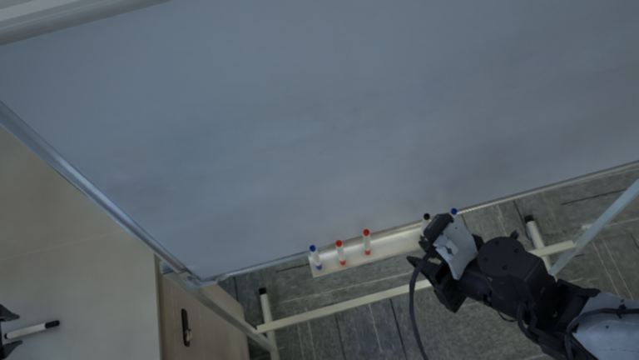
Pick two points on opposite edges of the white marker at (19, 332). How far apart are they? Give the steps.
Real size ≈ 7.6 cm
Edges: (4, 336), (44, 326)
Size in pixels = √((44 − 4)² + (336 − 326)²) = 41 px
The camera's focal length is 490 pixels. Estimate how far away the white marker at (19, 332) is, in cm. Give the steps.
Distance = focal length × real size / size in pixels = 490 × 7.6 / 41 = 90.8 cm
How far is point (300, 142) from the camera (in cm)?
57.7
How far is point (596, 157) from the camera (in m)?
0.83
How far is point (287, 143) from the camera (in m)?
0.57
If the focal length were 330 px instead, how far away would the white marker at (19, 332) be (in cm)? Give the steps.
Distance = focal length × real size / size in pixels = 330 × 7.6 / 41 = 61.2 cm
